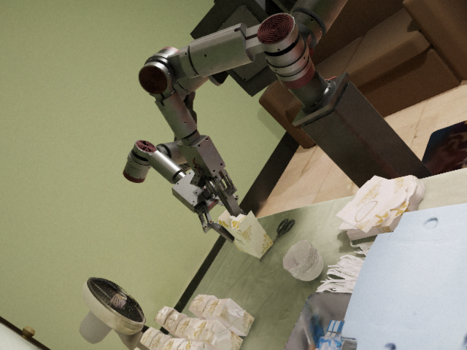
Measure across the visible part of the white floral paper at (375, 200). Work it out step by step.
True span ≈ 13.4 cm
Edges: (351, 224), (394, 182)
Span in pixels = √((394 - 351)² + (224 - 182)²) = 60 px
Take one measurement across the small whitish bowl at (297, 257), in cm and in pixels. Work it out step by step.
True span ≈ 8.0 cm
Edges: (284, 268), (309, 243)
Span in pixels = √((309 - 284)² + (268 - 243)²) = 35 px
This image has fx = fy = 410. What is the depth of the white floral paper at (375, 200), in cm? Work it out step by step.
Depth = focal length × true span / span in pixels = 410 × 13.4 / 60 = 91.6 cm
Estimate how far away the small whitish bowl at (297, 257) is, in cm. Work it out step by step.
Depth = focal length × true span / span in pixels = 410 × 8.0 / 35 = 93.7 cm
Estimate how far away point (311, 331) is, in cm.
76.9
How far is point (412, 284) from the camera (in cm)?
58.6
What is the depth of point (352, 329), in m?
0.61
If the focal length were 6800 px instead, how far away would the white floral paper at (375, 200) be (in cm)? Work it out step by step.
Depth = focal length × true span / span in pixels = 6800 × 13.4 / 60 = 1518.7 cm
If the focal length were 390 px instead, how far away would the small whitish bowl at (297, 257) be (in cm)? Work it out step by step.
Depth = focal length × true span / span in pixels = 390 × 8.0 / 35 = 89.1 cm
